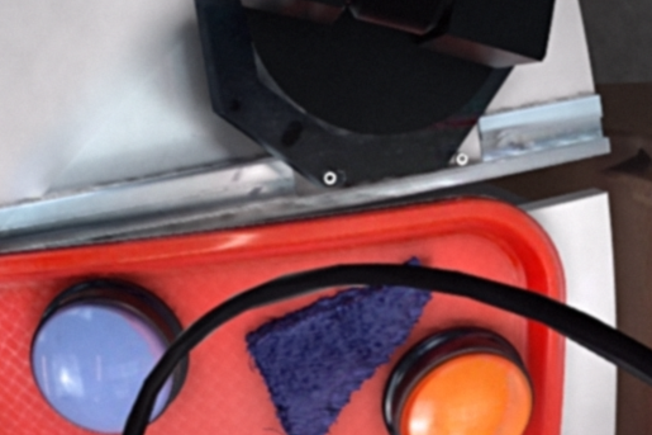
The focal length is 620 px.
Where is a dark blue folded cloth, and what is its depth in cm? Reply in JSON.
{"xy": [323, 348], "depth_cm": 29.4}
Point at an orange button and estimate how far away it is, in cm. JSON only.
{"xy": [450, 401], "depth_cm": 27.0}
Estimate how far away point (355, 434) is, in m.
0.311
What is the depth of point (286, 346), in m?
0.293
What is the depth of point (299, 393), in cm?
29.5
